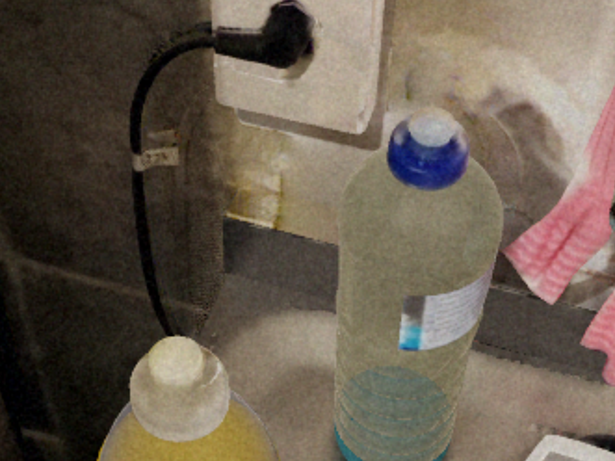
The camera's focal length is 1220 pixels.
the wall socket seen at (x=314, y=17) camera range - 51.5 centimetres
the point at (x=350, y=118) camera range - 55.2 centimetres
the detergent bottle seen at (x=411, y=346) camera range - 48.3 centimetres
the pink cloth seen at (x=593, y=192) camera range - 44.9 centimetres
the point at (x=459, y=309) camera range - 46.7 centimetres
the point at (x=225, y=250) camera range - 63.6 centimetres
